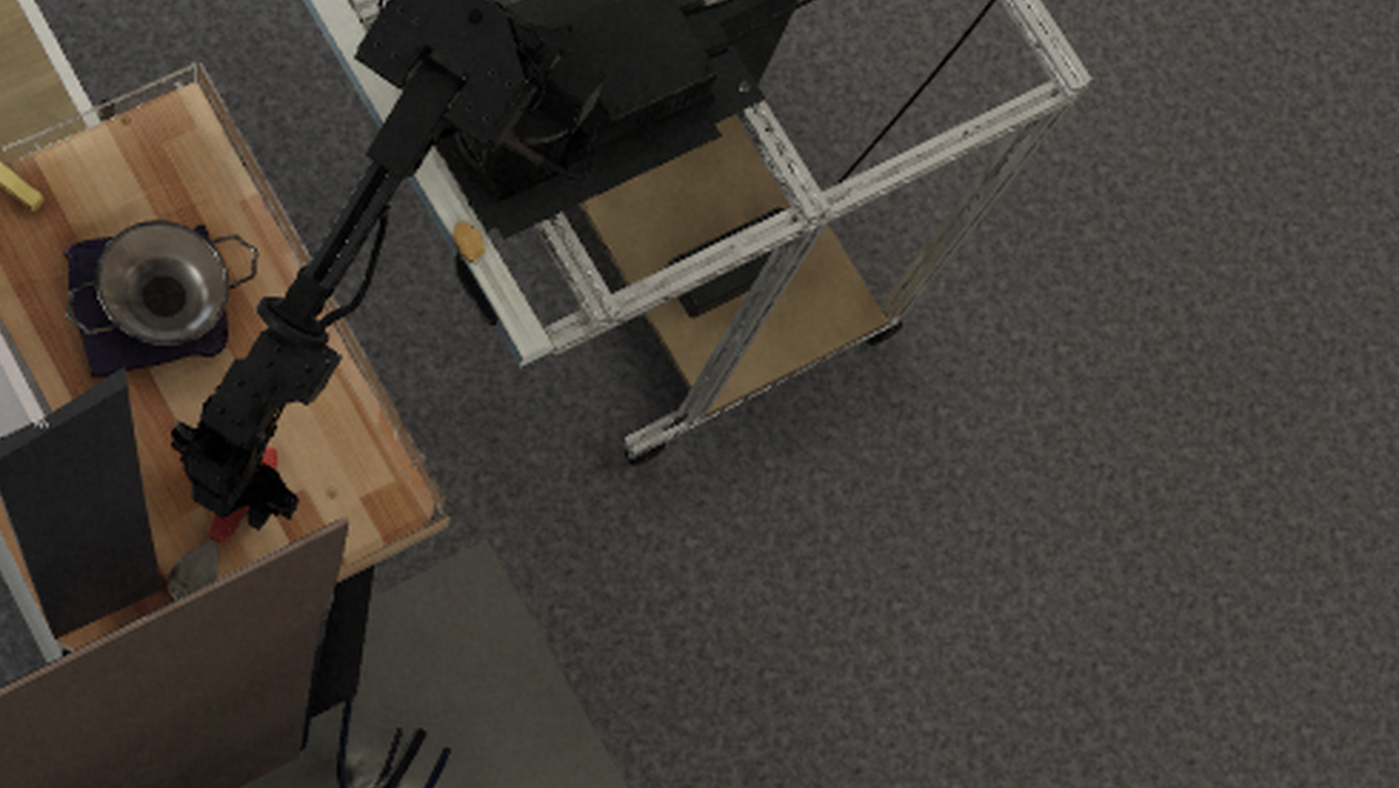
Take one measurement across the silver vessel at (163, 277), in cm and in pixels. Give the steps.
Real span ≈ 9.0 cm
Edge pixels: (153, 342), (172, 223)
Span in pixels = √((172 - 153)² + (342 - 223)²) = 121 px
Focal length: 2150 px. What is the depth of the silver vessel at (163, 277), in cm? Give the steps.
Distance from the camera = focal length · real span / span in pixels = 2150 · 9.0 / 121 = 159.9 cm
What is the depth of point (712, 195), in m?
2.254
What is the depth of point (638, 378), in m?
2.284
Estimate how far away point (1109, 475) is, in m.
2.313
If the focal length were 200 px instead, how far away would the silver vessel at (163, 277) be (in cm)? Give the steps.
Distance from the camera = focal length · real span / span in pixels = 200 · 9.0 / 121 = 14.9 cm
